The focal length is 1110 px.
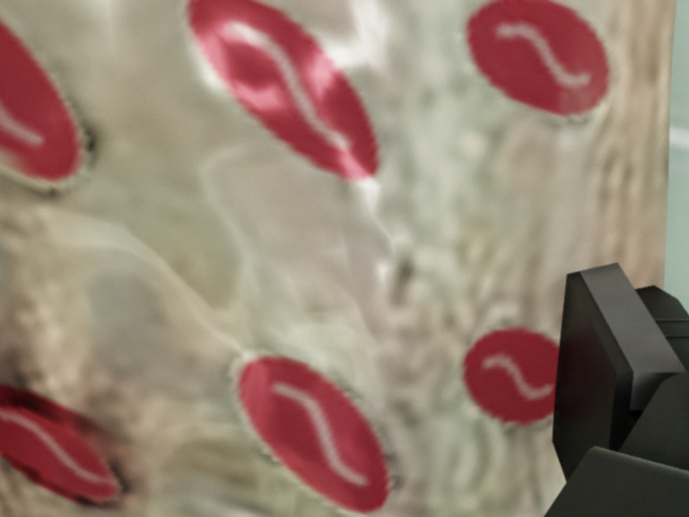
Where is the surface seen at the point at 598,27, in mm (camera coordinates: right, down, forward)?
(27, -24, 116)

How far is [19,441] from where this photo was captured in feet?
0.38

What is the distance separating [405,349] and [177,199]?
0.03 metres

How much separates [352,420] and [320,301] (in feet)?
0.05

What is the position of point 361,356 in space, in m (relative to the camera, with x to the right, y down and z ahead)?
(0.002, 0.010, 0.111)

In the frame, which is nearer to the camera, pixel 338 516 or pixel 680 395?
pixel 680 395

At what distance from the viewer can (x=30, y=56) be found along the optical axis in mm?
98

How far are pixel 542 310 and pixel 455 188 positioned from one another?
2.2 cm

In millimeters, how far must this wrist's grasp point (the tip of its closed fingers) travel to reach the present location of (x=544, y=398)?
35

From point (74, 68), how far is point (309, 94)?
2.1 centimetres

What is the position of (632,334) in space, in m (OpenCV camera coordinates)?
(0.029, 0.008, 0.111)

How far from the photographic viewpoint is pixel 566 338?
0.13 metres

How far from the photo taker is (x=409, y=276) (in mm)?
112

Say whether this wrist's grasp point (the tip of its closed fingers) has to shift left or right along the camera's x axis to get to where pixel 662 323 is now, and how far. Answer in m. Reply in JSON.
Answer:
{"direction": "right", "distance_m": 0.044}

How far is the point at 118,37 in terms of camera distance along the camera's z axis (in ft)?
0.32

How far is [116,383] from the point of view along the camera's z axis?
0.11 meters

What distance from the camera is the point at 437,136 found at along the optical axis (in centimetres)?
11.0

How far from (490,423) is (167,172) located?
4.8 cm

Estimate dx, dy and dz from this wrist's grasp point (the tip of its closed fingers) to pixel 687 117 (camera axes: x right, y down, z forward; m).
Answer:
(0.065, -0.030, 0.041)

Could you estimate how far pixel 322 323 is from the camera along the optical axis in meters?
0.11

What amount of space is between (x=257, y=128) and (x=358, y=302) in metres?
0.02

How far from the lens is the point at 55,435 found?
0.12m

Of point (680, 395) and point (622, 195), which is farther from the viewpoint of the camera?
point (622, 195)

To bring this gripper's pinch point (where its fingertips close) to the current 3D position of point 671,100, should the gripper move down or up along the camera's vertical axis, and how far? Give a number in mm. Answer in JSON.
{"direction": "up", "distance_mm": 33}
